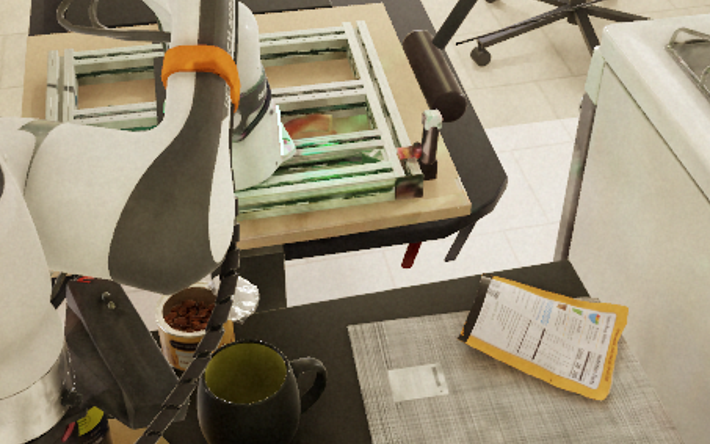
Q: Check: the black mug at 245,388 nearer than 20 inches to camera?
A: No
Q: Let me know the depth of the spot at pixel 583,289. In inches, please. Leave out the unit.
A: 48.7
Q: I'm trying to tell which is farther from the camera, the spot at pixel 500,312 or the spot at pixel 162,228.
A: spot at pixel 500,312
